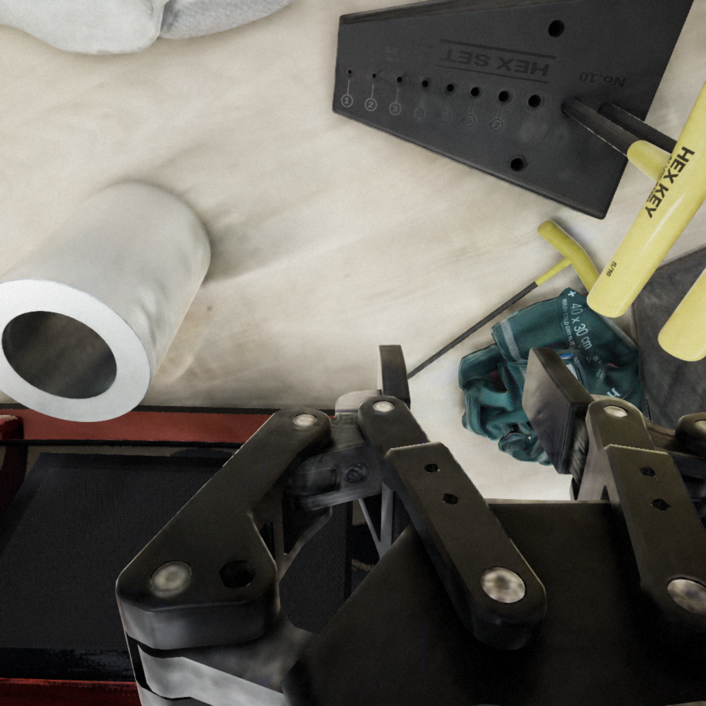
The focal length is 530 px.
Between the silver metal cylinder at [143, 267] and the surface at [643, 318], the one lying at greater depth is the surface at [643, 318].
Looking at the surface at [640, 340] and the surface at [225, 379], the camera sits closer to the surface at [640, 340].
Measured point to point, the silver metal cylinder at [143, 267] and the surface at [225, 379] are 202 mm apart.
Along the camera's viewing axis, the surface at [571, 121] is 330 mm out.
